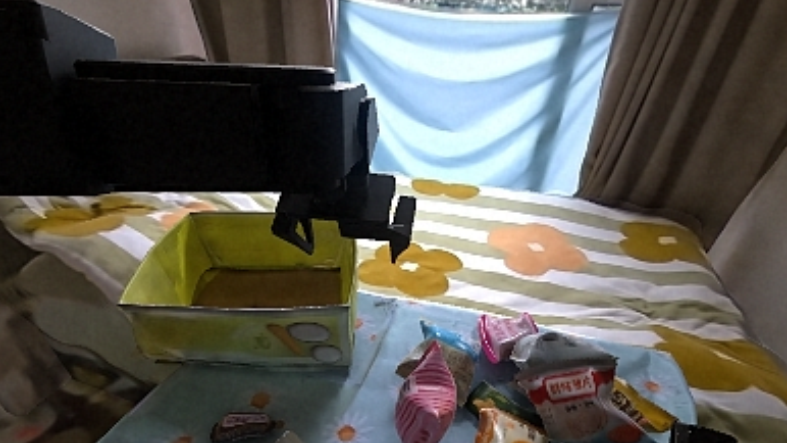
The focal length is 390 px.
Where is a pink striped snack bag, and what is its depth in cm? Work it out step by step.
Position in the image: (412, 421)
Endpoints: (399, 392), (450, 424)
Apparent size = √((450 − 399)² + (424 − 392)²) = 60 px
True size ≈ 6.6 cm
Distance = focal length × true size ÷ apparent size = 390 × 6.6 ÷ 60 = 42.9 cm
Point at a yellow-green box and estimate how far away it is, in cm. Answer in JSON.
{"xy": [217, 305], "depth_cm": 68.2}
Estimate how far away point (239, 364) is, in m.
0.584
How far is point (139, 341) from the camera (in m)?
0.563
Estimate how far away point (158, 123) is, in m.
0.235
